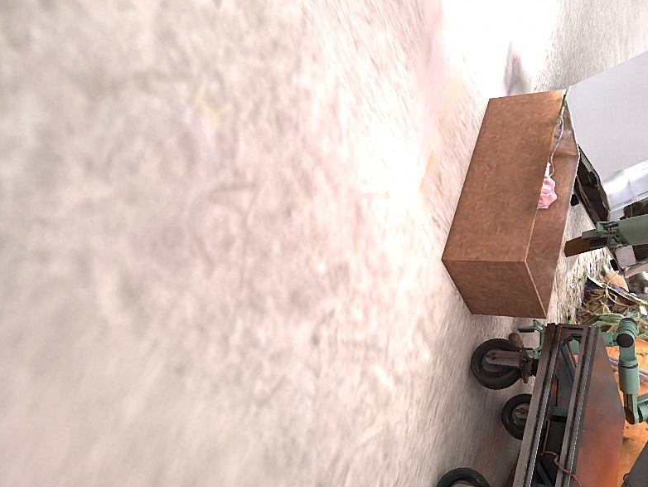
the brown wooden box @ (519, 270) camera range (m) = 1.64
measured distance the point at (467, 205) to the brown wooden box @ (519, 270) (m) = 0.25
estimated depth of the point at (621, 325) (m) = 2.03
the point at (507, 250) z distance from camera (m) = 1.65
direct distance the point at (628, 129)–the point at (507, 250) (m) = 0.91
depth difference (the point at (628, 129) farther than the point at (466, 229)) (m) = 0.47
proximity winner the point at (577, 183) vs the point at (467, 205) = point at (467, 205)
